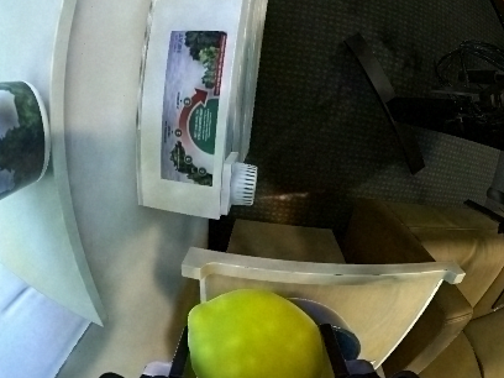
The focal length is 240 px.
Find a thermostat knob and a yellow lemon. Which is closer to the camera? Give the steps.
Thermostat knob: pixel (239, 184), depth ≈ 32.4 cm
Yellow lemon: pixel (266, 348), depth ≈ 7.4 cm
Compare the depths: 7.4 < 32.4
Closer to the camera: yellow lemon
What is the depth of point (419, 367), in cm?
34.9
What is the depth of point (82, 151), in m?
0.191
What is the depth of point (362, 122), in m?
0.882
